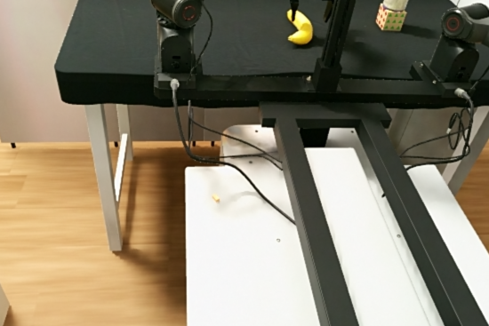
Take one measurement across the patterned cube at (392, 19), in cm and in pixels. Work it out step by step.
True size ≈ 7.3 cm
Edge pixels: (377, 15), (402, 23)
Size in pixels = √((402 − 377)² + (23 − 15)²) = 26 px
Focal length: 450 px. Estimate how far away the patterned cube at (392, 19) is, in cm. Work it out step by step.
Depth = focal length × true size / size in pixels = 450 × 7.3 / 26 = 126.3 cm
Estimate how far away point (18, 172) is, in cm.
173.1
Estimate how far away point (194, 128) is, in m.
1.883
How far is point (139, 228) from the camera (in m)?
1.592
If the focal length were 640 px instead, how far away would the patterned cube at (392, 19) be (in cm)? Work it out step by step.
Depth = focal length × true size / size in pixels = 640 × 7.3 / 26 = 179.7 cm
